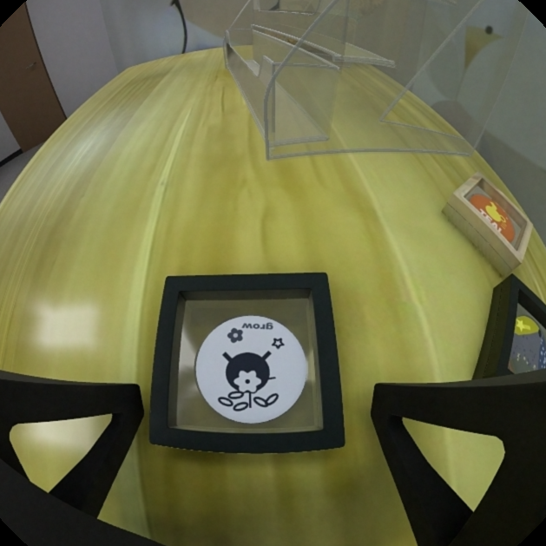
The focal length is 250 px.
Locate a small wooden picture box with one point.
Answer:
(506, 235)

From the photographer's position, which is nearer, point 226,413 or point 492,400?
point 492,400

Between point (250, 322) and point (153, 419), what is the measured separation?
53mm

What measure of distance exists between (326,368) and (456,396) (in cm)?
4.8

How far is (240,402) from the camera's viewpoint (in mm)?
82

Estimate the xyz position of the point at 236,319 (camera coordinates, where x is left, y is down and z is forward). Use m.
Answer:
(0.015, 0.018, 0.099)

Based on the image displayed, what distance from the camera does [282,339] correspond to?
0.09 metres

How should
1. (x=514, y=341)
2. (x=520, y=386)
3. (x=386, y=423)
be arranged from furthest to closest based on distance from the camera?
(x=514, y=341) → (x=386, y=423) → (x=520, y=386)

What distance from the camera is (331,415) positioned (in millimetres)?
73

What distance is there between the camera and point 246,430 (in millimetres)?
77

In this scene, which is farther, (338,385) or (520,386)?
(338,385)

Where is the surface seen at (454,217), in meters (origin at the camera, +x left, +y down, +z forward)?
(-0.125, -0.038, 0.140)

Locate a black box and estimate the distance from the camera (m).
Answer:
[255, 326], 0.097 m

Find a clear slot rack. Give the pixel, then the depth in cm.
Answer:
(342,70), 11.5 cm

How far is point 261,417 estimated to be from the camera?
0.261 feet

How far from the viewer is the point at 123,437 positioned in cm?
6.4

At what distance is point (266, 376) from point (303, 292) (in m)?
0.04

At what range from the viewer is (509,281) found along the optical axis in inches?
3.97

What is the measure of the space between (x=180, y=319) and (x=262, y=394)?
4.4 centimetres

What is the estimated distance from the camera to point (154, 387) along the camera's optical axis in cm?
7.7
